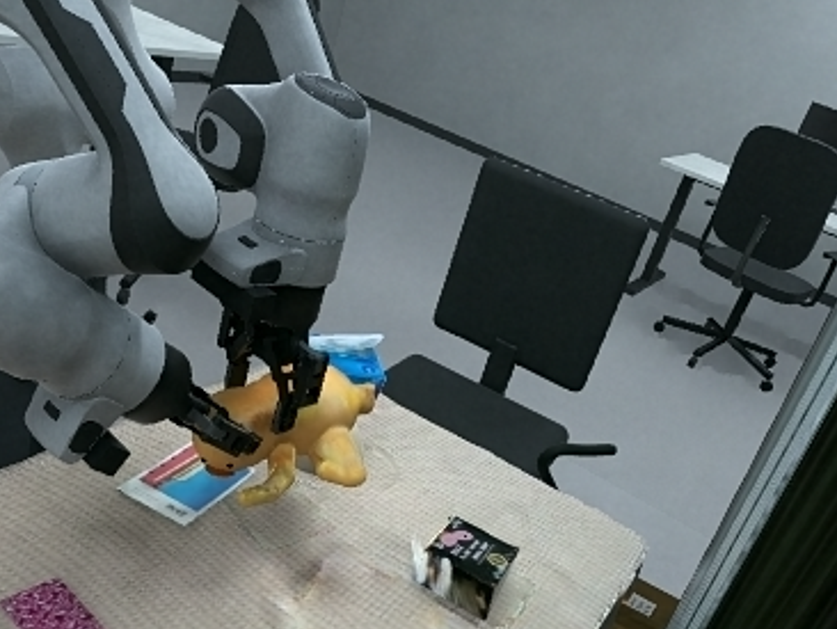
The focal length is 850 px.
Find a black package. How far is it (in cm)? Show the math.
Pixel: (479, 572)
Opposite edges: (414, 539), (502, 584)
Size in the image = sqrt((502 - 414)^2 + (584 - 539)^2) = 99 px
Physical size ≈ 11.1 cm
Depth = focal length * physical size / size in the image = 850 * 11.1 / 99 = 95.3 cm
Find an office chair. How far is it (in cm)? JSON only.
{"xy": [563, 280], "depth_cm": 186.5}
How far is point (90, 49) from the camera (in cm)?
57.2
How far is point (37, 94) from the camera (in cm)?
92.7
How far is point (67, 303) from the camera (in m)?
0.616
